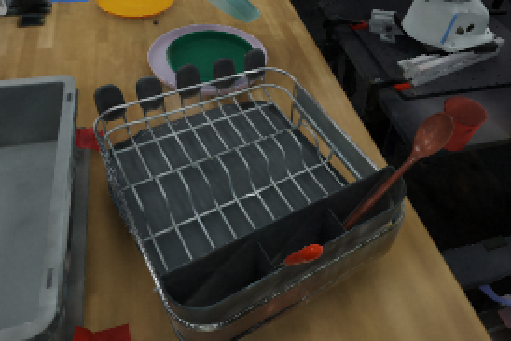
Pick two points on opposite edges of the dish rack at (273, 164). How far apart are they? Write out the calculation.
Real span ≈ 33.3 cm
Edge pixels: (130, 232), (341, 127)
Span in the image = sqrt((341 - 130)^2 + (232 - 127)^2) = 236 px
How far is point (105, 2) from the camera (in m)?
1.03
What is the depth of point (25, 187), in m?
0.63
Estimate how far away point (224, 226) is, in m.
0.59
